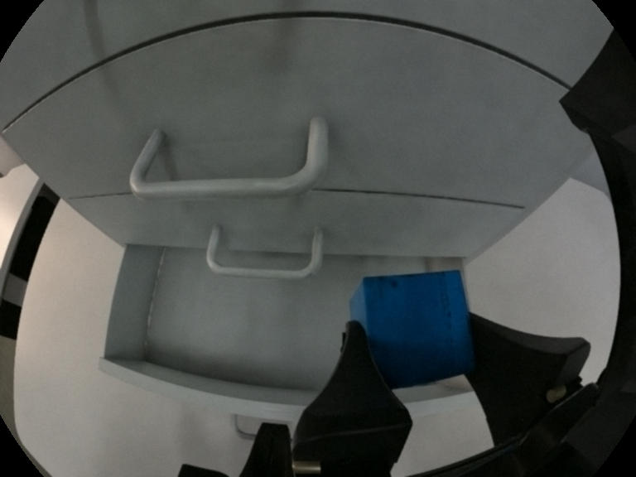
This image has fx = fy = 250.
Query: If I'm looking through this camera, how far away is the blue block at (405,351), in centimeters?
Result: 8.8
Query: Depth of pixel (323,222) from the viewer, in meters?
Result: 0.140
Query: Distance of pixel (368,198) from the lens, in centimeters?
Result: 11.7
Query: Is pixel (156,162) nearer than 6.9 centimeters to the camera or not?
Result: No.
